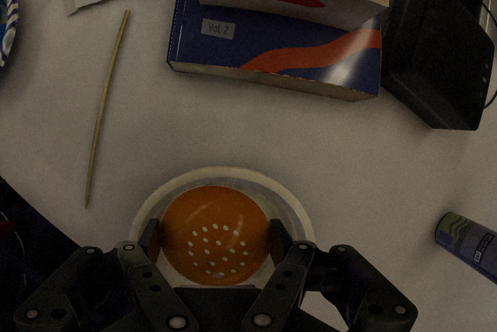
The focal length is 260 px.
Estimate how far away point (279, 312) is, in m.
0.070
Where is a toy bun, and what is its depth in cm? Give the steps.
Pixel: (229, 254)
Edge pixels: (160, 235), (271, 235)
Apparent size = 271 - 160 = 111 px
Real size ≈ 6.7 cm
Distance from the camera = focal length · real size / apparent size = 260 · 6.7 / 111 = 15.7 cm
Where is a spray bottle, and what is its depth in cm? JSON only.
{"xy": [479, 255], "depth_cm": 16.6}
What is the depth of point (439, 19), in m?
0.156
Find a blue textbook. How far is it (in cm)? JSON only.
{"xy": [312, 53], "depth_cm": 19.2}
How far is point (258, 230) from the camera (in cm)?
14.6
